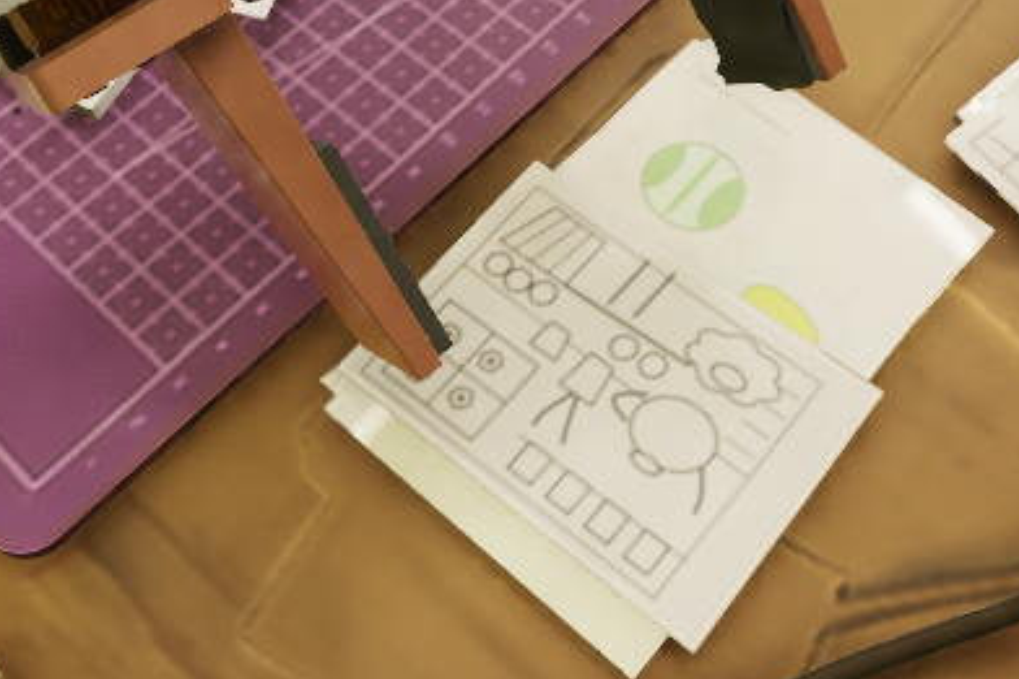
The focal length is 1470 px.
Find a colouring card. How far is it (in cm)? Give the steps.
Location: (679, 448)
Opposite edges: (447, 251), (788, 522)
Apparent size = √((788 − 447)² + (522 − 251)²) = 436 px
Physical size ≈ 7.9 cm
Depth = focal length × physical size / apparent size = 1470 × 7.9 / 436 = 26.6 cm
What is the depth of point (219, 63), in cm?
19.8
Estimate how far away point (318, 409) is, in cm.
26.5
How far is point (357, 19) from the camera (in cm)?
31.0
